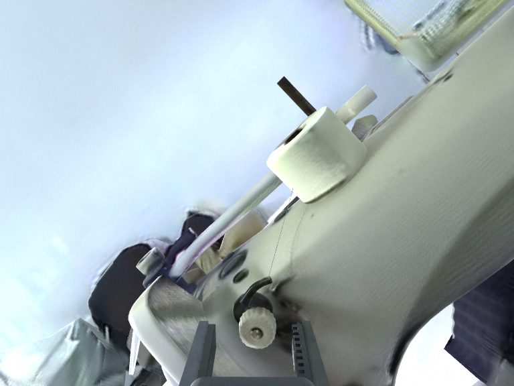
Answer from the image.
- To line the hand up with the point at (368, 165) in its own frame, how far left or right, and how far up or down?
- The sideways and vertical offset from the gripper's axis to the point at (368, 165) is 2.1 in right and 2.5 in up.
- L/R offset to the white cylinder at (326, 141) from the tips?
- My estimate is 1.3 in right.
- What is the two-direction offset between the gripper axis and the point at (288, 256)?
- 0.6 in right and 0.9 in up in the gripper's frame.
